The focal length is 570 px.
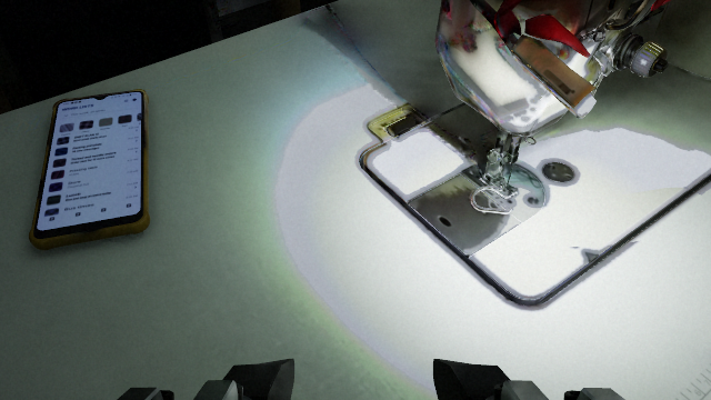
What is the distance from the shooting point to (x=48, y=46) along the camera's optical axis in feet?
3.32

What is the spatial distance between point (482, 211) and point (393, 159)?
0.08 metres

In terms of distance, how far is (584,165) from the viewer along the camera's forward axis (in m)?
0.45

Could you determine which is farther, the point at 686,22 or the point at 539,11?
the point at 686,22

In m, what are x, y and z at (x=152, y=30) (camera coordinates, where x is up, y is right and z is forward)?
(0.328, -0.392, 1.108)

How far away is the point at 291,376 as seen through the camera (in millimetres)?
172

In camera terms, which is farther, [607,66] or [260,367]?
[607,66]

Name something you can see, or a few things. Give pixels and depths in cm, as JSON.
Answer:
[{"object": "sewing machine plate", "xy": [470, 238], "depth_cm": 39.4}, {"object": "sewing machine tension knob", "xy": [651, 50], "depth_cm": 31.9}, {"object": "smartphone", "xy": [72, 201], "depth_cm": 40.6}]

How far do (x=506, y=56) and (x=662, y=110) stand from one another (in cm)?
24.4

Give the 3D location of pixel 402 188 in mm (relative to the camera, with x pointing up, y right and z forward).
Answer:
(9, 35, 429)

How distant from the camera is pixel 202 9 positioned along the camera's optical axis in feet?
3.77

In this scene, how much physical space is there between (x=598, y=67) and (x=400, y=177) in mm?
159

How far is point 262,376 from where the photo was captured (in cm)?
13.7

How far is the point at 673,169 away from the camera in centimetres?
44.4

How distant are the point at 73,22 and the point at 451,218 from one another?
0.89 meters

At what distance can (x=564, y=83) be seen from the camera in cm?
27.6

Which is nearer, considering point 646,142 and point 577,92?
point 577,92

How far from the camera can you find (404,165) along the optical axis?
0.45m
